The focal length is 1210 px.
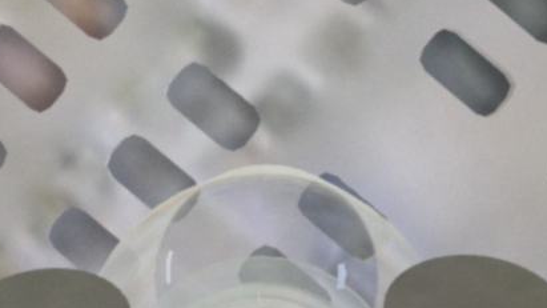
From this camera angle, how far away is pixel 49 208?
0.294 m

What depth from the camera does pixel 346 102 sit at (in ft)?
0.968

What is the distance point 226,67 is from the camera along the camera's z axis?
294 millimetres

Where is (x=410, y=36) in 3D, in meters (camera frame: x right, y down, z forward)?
(0.033, -0.028, 0.295)

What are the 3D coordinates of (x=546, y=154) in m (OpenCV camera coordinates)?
(0.066, 0.000, 0.297)

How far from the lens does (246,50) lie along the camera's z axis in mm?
294

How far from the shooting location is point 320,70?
0.295 metres

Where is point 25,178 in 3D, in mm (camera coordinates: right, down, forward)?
(-60, 6, 293)

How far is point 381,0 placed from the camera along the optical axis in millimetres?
295

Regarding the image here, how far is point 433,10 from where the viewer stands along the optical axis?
0.295m

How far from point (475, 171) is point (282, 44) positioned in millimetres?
56

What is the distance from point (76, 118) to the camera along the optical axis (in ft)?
0.963

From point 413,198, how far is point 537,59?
0.045 meters

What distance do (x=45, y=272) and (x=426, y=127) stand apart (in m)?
0.173

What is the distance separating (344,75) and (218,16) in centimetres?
3.3

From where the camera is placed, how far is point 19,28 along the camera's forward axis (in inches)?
11.52

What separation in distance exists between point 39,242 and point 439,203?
98mm

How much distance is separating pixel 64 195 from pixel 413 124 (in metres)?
0.086
